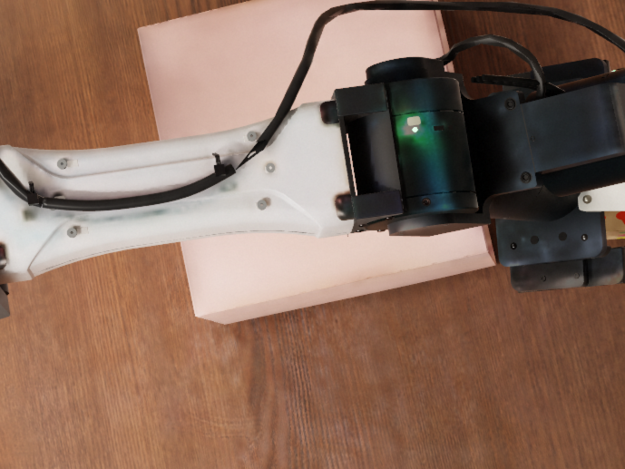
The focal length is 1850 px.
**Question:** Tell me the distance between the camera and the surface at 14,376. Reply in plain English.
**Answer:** 122.9 centimetres from the camera.

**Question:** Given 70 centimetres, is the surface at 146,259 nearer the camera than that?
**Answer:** no

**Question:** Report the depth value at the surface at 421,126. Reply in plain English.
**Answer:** Depth: 89.8 centimetres.

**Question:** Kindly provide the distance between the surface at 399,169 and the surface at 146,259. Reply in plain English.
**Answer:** Around 36.5 centimetres, point to point.

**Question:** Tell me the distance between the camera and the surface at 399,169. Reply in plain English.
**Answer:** That's 89.6 centimetres.

